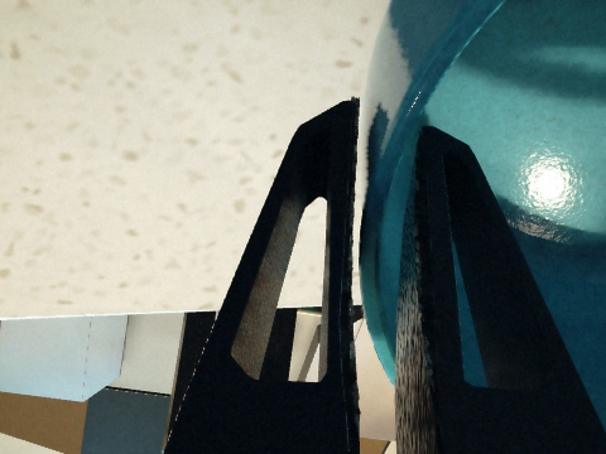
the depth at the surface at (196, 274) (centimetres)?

About 24.4 cm from the camera.

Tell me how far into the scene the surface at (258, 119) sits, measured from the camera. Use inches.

8.5 in, roughly.

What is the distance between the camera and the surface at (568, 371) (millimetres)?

Looks like 82 mm.

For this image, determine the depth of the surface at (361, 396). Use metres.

It's roughly 1.130 m from the lens.

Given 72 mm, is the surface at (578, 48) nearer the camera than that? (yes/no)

no

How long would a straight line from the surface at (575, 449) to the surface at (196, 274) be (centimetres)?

17.8 cm

